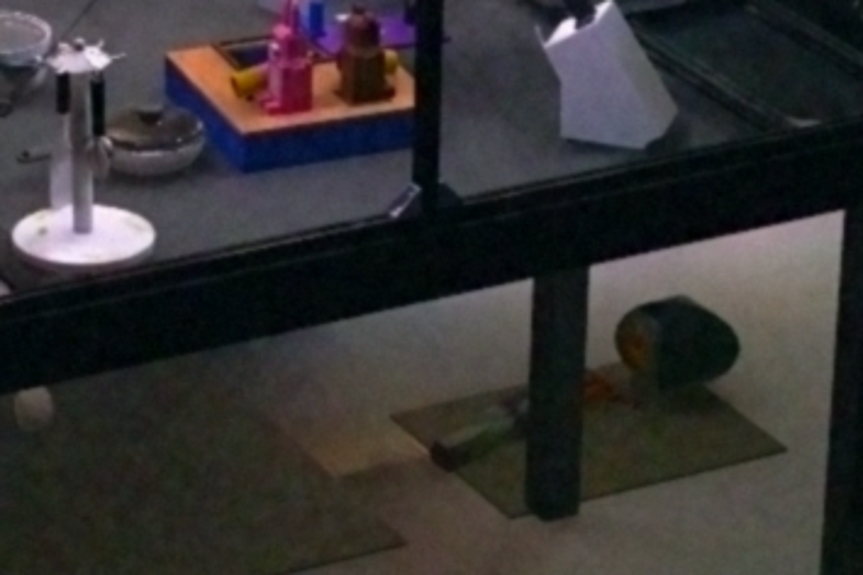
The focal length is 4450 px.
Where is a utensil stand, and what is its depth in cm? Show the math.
Position in the image: (115, 232)
Edge pixels: (84, 42), (84, 272)
Size in pixels = 272 - 42 = 230 px
True size ≈ 22.0 cm
Distance = focal length * true size / size in pixels = 4450 * 22.0 / 230 = 425.7 cm
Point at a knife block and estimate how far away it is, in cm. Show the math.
Position in the image: (610, 64)
Edge pixels: (560, 22), (636, 150)
Size in pixels = sqrt((636 - 560)^2 + (150 - 22)^2) = 149 px
True size ≈ 15.4 cm
Distance = focal length * true size / size in pixels = 4450 * 15.4 / 149 = 459.9 cm
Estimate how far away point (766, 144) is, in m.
4.503
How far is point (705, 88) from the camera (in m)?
4.657
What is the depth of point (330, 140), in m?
4.491
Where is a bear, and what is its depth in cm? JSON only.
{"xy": [352, 64], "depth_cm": 450.6}
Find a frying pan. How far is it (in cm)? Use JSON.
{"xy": [145, 164], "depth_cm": 444.3}
